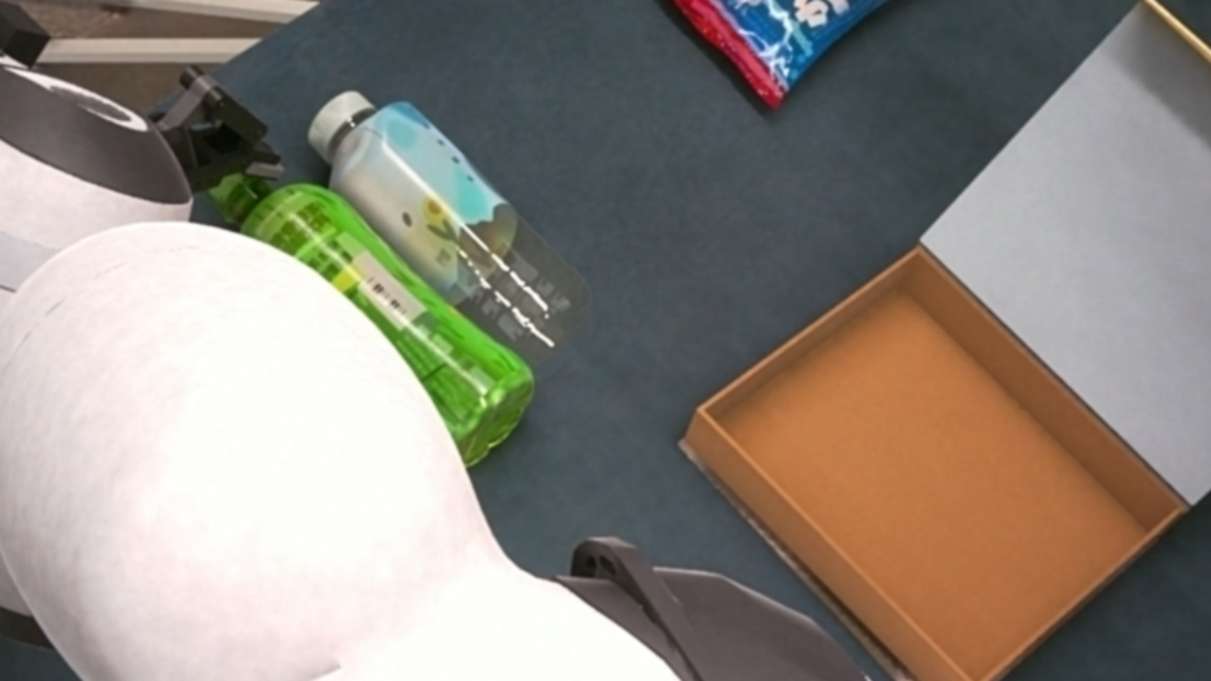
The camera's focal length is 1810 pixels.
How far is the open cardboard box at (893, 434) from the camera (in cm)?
94.9
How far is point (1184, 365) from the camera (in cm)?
93.6
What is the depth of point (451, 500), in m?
0.389
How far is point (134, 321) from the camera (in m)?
0.412
